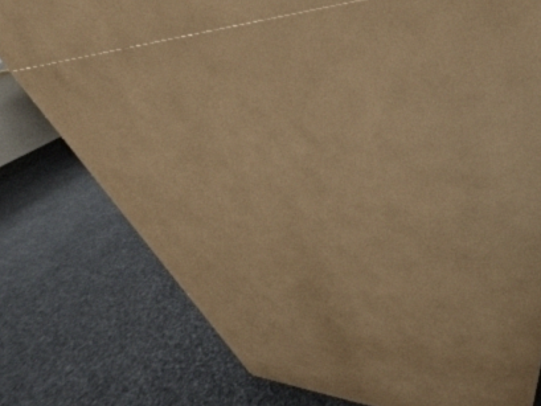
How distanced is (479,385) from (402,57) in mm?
566

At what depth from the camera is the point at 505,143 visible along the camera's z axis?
0.229 metres

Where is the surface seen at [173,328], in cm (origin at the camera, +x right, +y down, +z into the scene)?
(-27.4, 39.1, 120.7)

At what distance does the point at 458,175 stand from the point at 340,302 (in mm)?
316

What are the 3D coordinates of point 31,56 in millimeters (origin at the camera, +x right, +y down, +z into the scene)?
(-280, -188, 468)

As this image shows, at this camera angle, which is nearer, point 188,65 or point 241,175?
point 188,65

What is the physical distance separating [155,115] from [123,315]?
1.101m

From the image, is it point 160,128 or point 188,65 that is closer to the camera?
point 188,65

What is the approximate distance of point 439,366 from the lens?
1.705 ft

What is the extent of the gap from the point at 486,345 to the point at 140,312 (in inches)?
46.04

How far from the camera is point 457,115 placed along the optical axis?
0.237 m

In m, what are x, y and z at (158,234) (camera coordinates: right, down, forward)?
(-0.177, 0.048, 0.639)

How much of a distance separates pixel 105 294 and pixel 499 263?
1.471m

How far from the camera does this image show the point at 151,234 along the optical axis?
650 millimetres

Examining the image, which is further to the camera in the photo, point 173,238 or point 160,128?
point 173,238

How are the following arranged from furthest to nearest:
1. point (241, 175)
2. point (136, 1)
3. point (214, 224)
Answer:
point (214, 224), point (241, 175), point (136, 1)

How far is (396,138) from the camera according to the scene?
0.922 feet

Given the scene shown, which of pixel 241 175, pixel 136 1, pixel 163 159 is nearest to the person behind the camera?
pixel 136 1

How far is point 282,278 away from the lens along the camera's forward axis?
553mm

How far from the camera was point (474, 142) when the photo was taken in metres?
0.243

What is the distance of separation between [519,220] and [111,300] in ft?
4.772

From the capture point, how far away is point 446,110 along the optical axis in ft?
0.782

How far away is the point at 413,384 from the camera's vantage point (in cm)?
60.1
